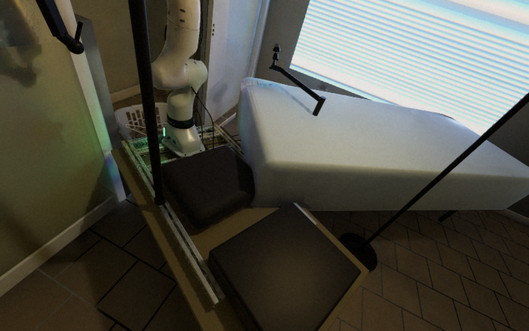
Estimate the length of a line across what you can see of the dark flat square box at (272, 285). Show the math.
Real size ≈ 40.6 cm
Opposite edges: (235, 308), (336, 246)
Apparent size = √((336 - 235)² + (308 - 246)²) = 119 px
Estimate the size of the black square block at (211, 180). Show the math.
Real size ≈ 34.6 cm
Opposite edges: (174, 201), (245, 162)
Apparent size = √((245 - 174)² + (201 - 162)²) = 81 px
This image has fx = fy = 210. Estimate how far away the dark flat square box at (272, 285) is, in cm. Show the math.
Depth = focal length · real size / apparent size = 210 · 40.6 / 119 = 71.6 cm
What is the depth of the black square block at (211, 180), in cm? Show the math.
Depth = focal length · real size / apparent size = 210 · 34.6 / 81 = 89.7 cm
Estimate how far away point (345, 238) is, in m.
1.390
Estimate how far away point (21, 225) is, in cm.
78.3
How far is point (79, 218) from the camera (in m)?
1.008
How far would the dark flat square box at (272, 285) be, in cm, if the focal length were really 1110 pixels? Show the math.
Depth = focal length · real size / apparent size = 1110 · 40.6 / 119 = 378.7 cm
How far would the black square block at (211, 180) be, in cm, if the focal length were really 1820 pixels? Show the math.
Depth = focal length · real size / apparent size = 1820 · 34.6 / 81 = 777.4 cm
